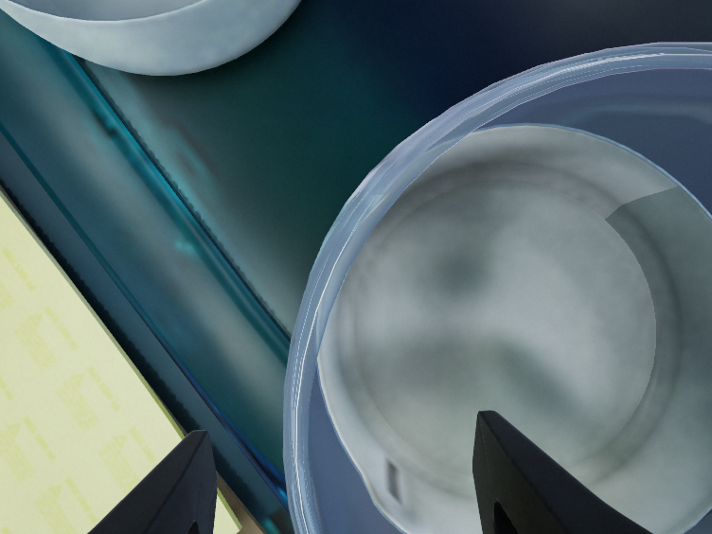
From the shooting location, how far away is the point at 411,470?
0.918 ft

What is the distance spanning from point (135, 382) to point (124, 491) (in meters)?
0.05

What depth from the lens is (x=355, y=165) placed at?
0.30 meters

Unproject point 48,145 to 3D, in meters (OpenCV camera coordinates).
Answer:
(-0.145, -0.058, 0.294)

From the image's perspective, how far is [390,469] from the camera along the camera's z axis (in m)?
0.26

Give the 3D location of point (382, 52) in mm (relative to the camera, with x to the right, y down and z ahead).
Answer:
(13, -103, 299)

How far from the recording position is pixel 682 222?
24.6 cm

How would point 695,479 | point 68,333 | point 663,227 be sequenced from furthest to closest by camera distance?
point 68,333, point 663,227, point 695,479

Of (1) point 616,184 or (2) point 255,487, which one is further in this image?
(2) point 255,487

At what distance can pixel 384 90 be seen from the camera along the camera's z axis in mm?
298

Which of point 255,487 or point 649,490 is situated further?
point 255,487

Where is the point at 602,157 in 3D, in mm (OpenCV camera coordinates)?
(97, -43, 244)

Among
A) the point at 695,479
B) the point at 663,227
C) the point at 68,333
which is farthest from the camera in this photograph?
the point at 68,333

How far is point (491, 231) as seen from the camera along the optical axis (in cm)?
28.6

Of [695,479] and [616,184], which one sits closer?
[695,479]

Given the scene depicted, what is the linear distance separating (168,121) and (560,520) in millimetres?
277

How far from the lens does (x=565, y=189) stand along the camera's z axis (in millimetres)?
284

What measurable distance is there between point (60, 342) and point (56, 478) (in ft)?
0.20

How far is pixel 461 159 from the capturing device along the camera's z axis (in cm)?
26.7

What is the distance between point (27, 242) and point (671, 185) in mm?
275

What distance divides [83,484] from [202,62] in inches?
7.74

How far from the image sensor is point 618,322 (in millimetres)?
283

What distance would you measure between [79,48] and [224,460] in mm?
192
